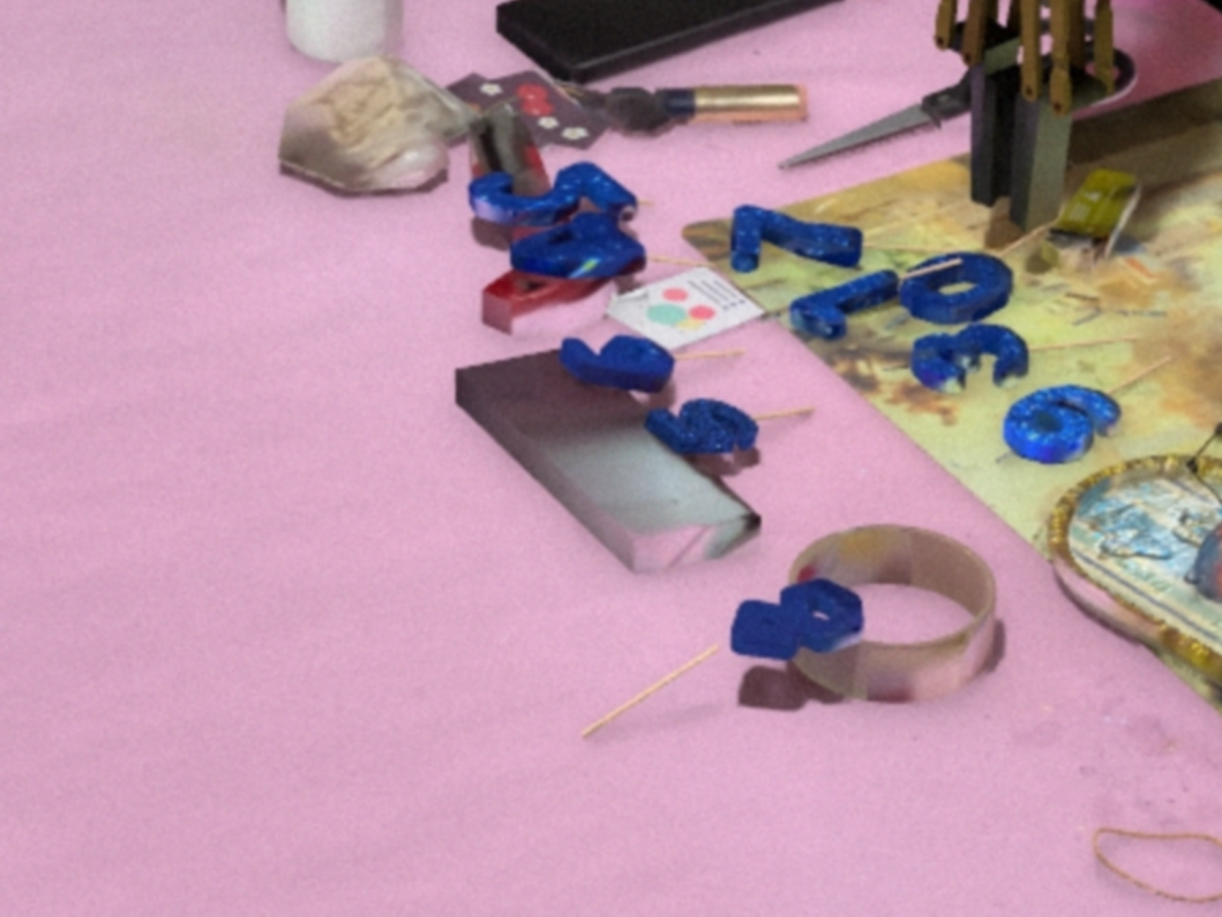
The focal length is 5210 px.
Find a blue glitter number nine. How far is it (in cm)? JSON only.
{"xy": [1032, 432], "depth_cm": 229.5}
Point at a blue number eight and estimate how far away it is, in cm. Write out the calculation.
Pixel: (776, 634)
Edge pixels: (731, 632), (861, 608)
Apparent size = √((861 − 731)² + (632 − 608)²) = 132 px
True size ≈ 5.6 cm
Depth = focal length × true size ÷ apparent size = 5210 × 5.6 ÷ 132 = 221.0 cm
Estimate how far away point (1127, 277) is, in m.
2.421
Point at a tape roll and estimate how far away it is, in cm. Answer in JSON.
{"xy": [890, 672], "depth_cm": 214.0}
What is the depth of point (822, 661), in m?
2.152
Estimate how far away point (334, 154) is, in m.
2.476
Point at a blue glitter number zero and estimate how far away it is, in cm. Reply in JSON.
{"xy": [969, 301], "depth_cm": 238.4}
